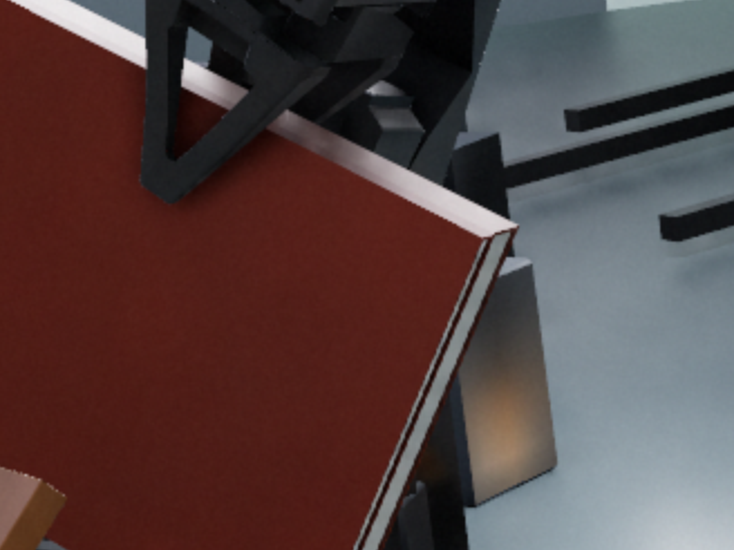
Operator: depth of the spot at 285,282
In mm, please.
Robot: 1123
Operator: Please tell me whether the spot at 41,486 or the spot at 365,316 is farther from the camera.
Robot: spot at 365,316
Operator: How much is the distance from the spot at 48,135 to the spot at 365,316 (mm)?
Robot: 132
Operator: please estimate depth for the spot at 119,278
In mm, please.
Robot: 1147
